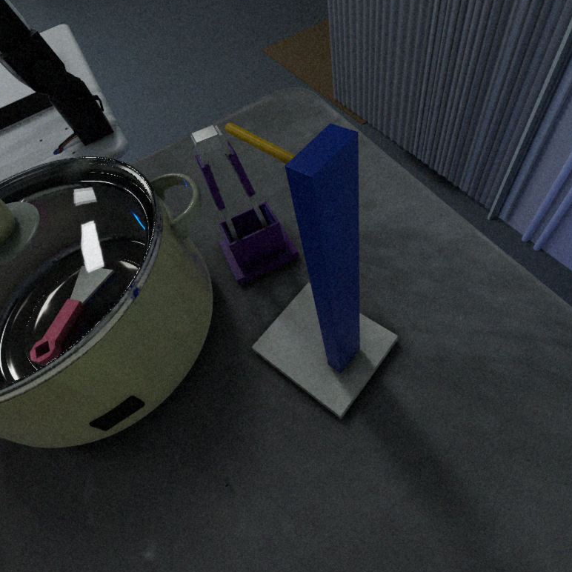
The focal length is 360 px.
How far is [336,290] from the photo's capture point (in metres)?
0.208

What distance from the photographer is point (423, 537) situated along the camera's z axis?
0.255 m

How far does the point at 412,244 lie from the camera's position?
391mm

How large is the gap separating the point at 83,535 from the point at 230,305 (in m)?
0.234

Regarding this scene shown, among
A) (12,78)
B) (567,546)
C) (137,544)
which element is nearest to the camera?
(567,546)

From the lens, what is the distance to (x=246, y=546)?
0.270m

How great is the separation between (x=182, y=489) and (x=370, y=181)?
0.393m

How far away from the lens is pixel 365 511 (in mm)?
269

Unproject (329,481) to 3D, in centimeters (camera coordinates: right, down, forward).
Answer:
(3.4, 15.6, 28.4)

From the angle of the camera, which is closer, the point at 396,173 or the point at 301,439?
the point at 301,439

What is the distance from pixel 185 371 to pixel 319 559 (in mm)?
179

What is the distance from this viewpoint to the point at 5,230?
0.250 meters

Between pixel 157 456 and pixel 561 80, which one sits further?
pixel 561 80

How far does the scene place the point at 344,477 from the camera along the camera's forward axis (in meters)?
0.283

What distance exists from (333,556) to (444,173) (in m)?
1.445

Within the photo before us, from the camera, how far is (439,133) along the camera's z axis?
1322 mm

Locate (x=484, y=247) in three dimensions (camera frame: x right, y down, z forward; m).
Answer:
(0.208, -0.040, 0.374)
